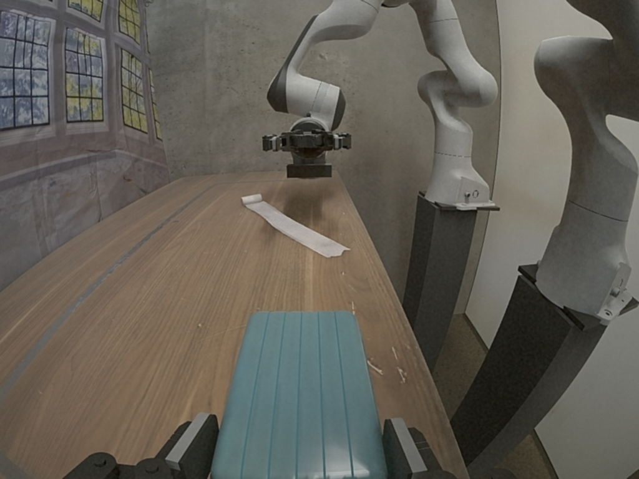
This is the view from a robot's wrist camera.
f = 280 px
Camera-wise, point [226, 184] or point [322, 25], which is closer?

point [322, 25]

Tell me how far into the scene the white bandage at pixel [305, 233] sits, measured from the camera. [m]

0.540

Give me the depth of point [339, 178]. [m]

1.041

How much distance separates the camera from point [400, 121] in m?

1.146

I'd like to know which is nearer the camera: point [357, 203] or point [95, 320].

point [95, 320]

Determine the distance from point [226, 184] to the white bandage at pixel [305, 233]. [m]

0.580

